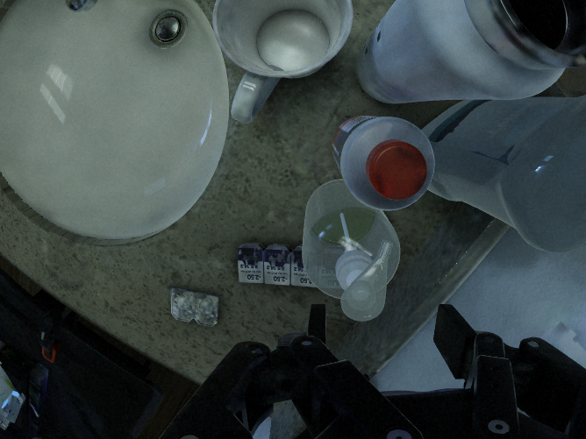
What's the image-vertical offset of the point at (313, 131) from the gripper's line in the wrist camera (m)? Leave out the unit. Positive means up.
=> 0.111
Is moving up or moving down in the wrist cam view what aims the gripper at the point at (375, 5)?
=> up
To center the gripper on the point at (344, 172), go left or right?
=> left
Which way to the blister strip at (282, 268) from the tool tip, left or right?
=> left
Must the end effector translate rightward to align with the point at (375, 5)?
=> Yep
camera to the blister strip at (282, 268) distance pls
Give it in m. Leave out the unit.
=> 0.365
How far does the point at (313, 131) sit to either side of the jaws (m)? Leave out the unit. Use signs: + is right.
=> -0.037
